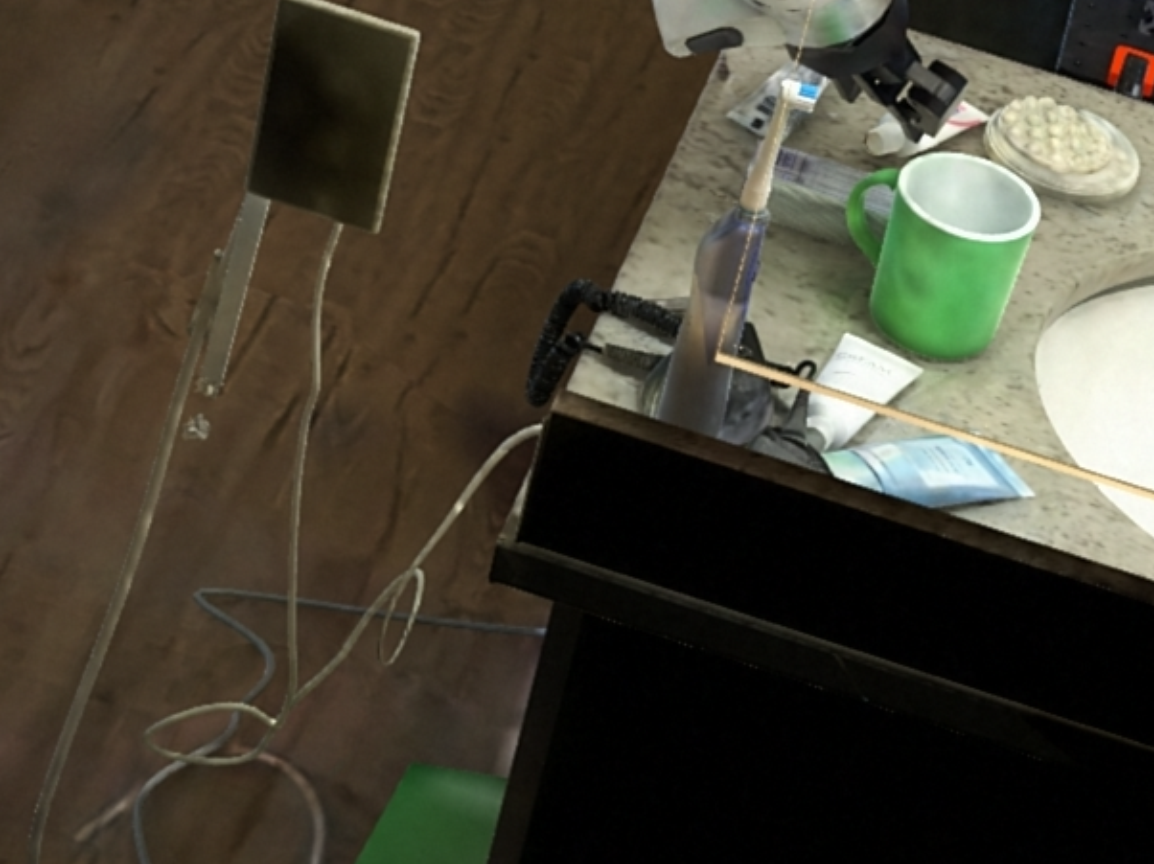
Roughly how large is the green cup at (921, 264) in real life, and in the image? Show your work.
Real span ≈ 10.7 cm
Edges: (893, 341), (963, 155)
Apparent span = sqrt((963 - 893)^2 + (341 - 155)^2) = 199 px
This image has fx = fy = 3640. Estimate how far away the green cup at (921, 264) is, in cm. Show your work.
Distance = focal length * real span / apparent span = 3640 * 10.7 / 199 = 195.7 cm
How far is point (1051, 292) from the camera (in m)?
2.017
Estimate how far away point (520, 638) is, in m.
2.956
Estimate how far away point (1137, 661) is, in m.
1.695
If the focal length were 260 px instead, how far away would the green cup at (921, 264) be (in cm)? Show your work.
Distance = focal length * real span / apparent span = 260 * 10.7 / 199 = 14.0 cm
